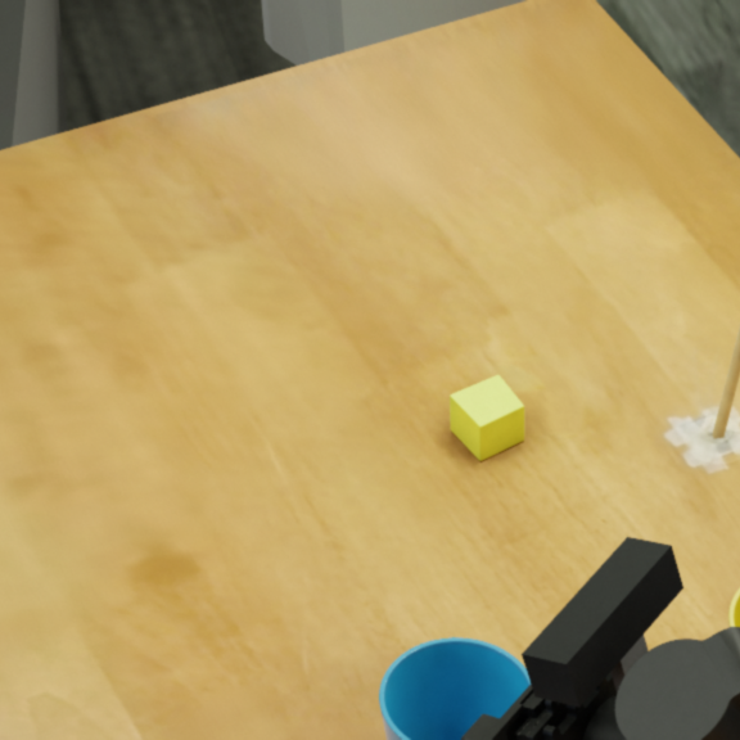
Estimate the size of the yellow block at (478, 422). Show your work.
Physical span ≈ 4.4 cm
Edge pixels: (454, 434), (521, 402)
Span in pixels = √((521 - 454)² + (434 - 402)²) = 74 px
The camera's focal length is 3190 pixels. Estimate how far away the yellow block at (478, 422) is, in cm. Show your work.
Distance from the camera = focal length · physical span / span in pixels = 3190 · 4.4 / 74 = 189.7 cm
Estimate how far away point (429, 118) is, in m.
2.021
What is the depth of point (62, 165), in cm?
197.9
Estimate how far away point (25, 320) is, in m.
1.875
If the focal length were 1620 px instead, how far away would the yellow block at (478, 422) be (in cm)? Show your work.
Distance from the camera = focal length · physical span / span in pixels = 1620 · 4.4 / 74 = 96.3 cm
